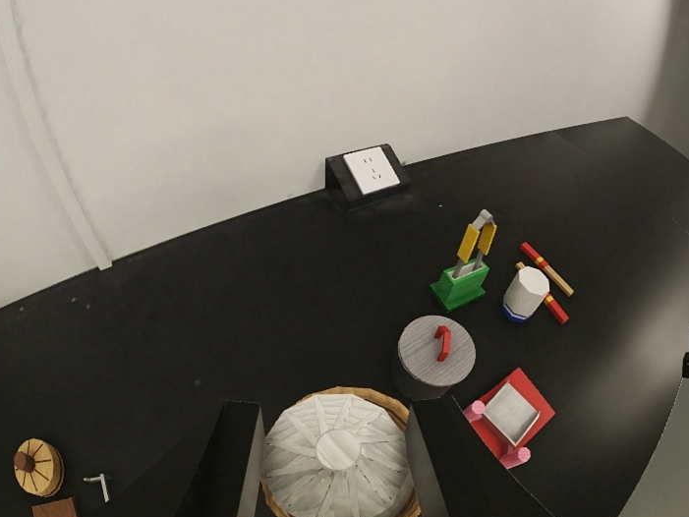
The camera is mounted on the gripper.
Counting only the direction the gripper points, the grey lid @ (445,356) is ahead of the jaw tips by 19.1cm.
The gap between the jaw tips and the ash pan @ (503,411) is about 32.1cm.
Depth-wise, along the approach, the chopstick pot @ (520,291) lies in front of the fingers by 28.6cm.
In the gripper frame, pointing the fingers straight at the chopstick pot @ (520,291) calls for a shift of 26.8cm to the right and 8.0cm down.
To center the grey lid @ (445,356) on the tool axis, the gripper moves 12.3cm to the right and 10.7cm down.
